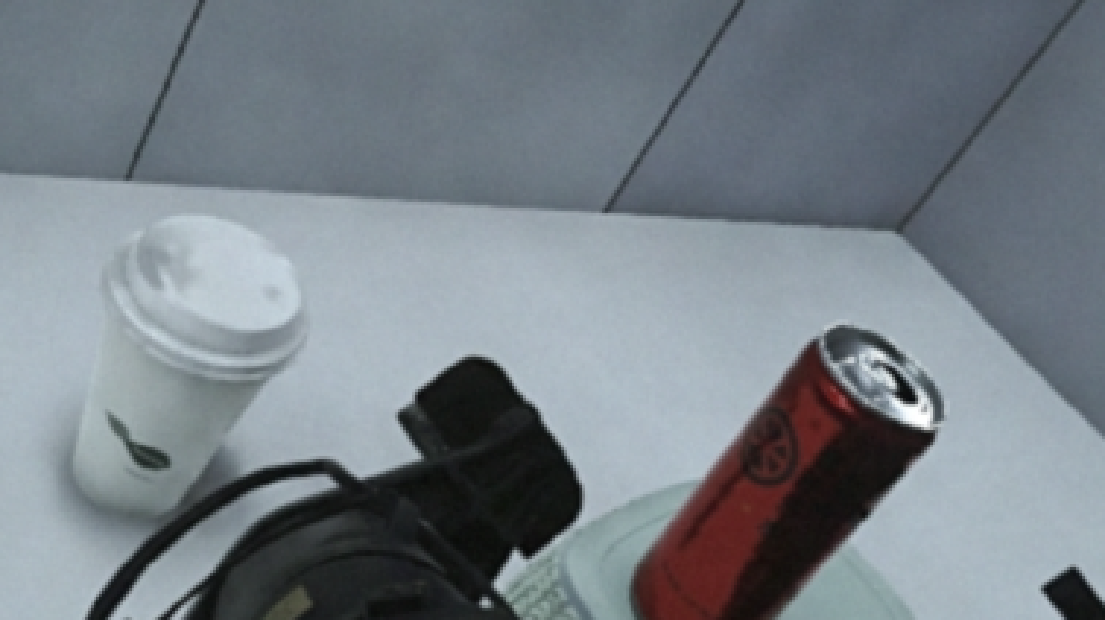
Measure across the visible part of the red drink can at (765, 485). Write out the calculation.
True size: about 5.5 cm
Edges: (725, 450), (837, 549)
Apparent size = sqrt((837 - 725)^2 + (549 - 450)^2) = 149 px
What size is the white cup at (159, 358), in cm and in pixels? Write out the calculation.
True size: about 13.6 cm
Edges: (73, 462), (262, 236)
Apparent size = sqrt((262 - 73)^2 + (462 - 236)^2) = 295 px
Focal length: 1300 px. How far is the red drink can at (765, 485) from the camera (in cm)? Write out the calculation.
Depth = focal length * true size / apparent size = 1300 * 5.5 / 149 = 48.0 cm
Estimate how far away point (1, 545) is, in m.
0.555
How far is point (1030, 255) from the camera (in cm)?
119.0
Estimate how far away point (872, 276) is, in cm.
118.5
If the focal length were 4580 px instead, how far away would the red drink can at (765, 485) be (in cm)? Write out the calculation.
Depth = focal length * true size / apparent size = 4580 * 5.5 / 149 = 169.1 cm
